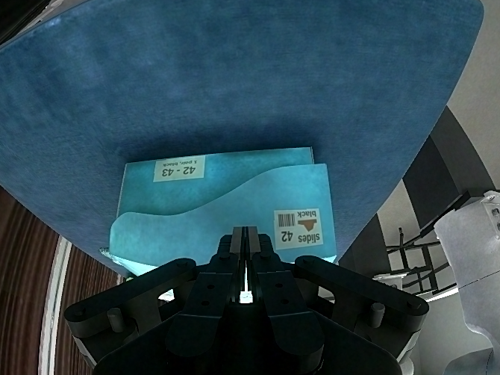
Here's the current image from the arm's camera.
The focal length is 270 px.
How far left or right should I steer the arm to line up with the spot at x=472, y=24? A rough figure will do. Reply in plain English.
The side offset from the fingertips to the spot at x=472, y=24 works out to 18 centimetres to the right.
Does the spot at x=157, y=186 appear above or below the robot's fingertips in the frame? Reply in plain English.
In the frame, the spot at x=157, y=186 is above the robot's fingertips.
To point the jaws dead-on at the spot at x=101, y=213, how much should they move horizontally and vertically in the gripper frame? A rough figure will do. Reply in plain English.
The in-plane displacement from the gripper axis to the spot at x=101, y=213 amounts to 22 centimetres to the left and 5 centimetres down.
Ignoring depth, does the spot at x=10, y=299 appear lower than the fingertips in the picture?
Yes.
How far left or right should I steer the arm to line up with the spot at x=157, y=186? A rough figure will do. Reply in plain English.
The side offset from the fingertips to the spot at x=157, y=186 works out to 9 centimetres to the left.
